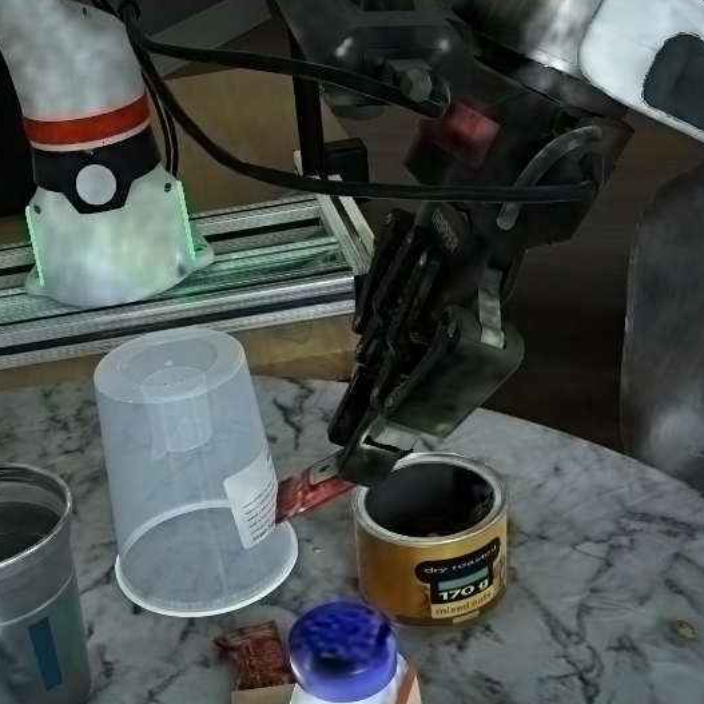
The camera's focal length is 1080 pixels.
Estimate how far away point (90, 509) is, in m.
0.741
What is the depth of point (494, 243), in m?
0.395
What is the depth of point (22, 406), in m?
0.882
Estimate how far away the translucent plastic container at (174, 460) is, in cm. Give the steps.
Actual size ≈ 16.7 cm
Edge pixels: (144, 335), (222, 613)
Size in pixels = sqrt((222 - 144)^2 + (613 - 335)^2) = 289 px
Distance from the camera = focal length * actual size / size in pixels = 1080 * 16.7 / 289 = 62.4 cm
